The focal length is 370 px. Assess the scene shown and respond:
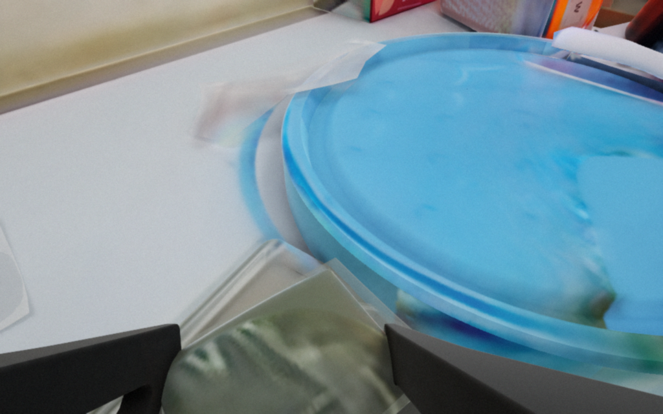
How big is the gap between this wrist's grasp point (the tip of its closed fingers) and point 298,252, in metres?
0.115

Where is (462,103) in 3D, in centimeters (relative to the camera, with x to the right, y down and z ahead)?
(9.7, -7.7, 27.5)

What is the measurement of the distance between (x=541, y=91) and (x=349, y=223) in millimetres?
214

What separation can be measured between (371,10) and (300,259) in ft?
1.228

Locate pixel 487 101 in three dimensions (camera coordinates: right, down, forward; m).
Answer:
(0.117, -0.079, 0.277)

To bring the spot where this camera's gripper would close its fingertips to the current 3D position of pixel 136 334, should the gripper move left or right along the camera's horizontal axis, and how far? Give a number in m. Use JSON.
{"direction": "left", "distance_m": 0.024}

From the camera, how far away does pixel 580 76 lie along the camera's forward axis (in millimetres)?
308

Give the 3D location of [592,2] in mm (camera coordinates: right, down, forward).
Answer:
(256, -201, 365)

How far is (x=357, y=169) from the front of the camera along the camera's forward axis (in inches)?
8.62

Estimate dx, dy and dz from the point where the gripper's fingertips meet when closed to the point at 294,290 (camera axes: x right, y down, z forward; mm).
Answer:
(2, -13, 4)

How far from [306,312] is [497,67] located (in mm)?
315

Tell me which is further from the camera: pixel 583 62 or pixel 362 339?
pixel 583 62

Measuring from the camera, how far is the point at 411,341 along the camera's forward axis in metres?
0.060

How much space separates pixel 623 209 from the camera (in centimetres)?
19.4

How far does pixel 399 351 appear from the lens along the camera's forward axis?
0.067 m

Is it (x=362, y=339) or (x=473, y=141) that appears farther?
(x=473, y=141)

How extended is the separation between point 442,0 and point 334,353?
0.499 m

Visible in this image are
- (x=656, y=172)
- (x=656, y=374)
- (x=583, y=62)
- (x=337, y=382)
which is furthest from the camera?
(x=583, y=62)

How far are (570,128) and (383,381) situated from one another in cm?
25.0

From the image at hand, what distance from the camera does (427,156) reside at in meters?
0.228

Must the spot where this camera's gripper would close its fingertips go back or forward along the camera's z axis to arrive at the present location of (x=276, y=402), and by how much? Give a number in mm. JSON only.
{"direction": "back", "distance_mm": 19}

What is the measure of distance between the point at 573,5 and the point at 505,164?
25.4cm

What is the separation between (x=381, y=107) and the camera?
272 millimetres

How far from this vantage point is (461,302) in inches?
5.74

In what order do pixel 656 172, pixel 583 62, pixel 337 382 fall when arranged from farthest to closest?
pixel 583 62 → pixel 656 172 → pixel 337 382

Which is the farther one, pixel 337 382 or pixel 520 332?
pixel 520 332

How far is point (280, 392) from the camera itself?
7.0 centimetres
